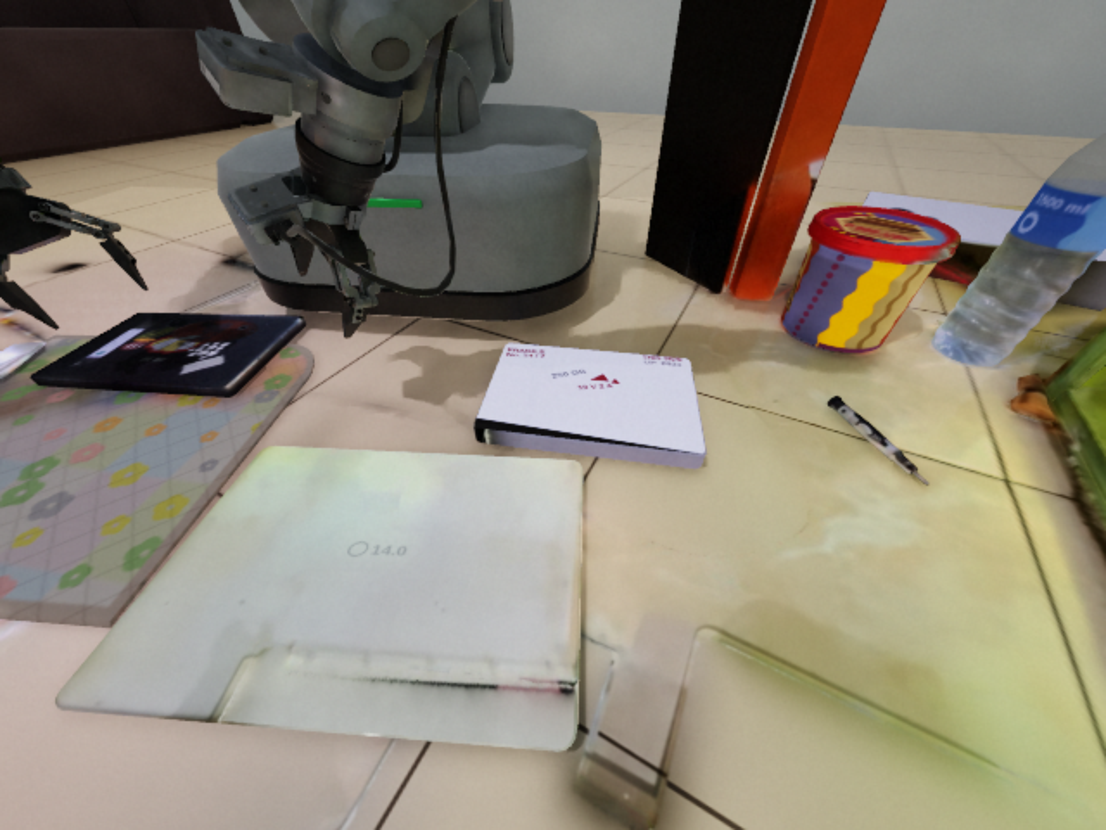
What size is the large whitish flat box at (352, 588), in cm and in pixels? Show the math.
Physical size ≈ 36.1 cm
Opposite edges: (157, 572), (580, 607)
Apparent size = √((580 - 157)² + (607 - 572)²) = 424 px
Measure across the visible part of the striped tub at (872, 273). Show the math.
Physical size ≈ 22.3 cm
Opposite edges: (849, 352), (891, 209)
Apparent size = √((891 - 849)² + (352 - 209)²) = 149 px
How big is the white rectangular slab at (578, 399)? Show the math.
Physical size ≈ 26.5 cm
Opposite edges: (487, 389), (699, 414)
Apparent size = √((699 - 487)² + (414 - 389)²) = 213 px
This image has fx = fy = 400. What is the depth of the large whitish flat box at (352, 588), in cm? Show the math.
Depth = focal length × physical size / apparent size = 400 × 36.1 / 424 = 34.1 cm
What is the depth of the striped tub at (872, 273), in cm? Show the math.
Depth = focal length × physical size / apparent size = 400 × 22.3 / 149 = 59.9 cm
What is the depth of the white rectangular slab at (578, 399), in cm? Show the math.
Depth = focal length × physical size / apparent size = 400 × 26.5 / 213 = 49.8 cm
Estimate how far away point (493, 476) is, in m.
0.425
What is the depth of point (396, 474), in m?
0.426
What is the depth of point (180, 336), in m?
0.635
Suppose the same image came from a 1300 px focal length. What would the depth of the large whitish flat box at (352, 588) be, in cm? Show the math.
Depth = focal length × physical size / apparent size = 1300 × 36.1 / 424 = 110.7 cm
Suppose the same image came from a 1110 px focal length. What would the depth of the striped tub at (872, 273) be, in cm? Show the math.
Depth = focal length × physical size / apparent size = 1110 × 22.3 / 149 = 166.1 cm
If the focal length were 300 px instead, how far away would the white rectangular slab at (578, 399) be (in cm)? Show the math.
Depth = focal length × physical size / apparent size = 300 × 26.5 / 213 = 37.3 cm
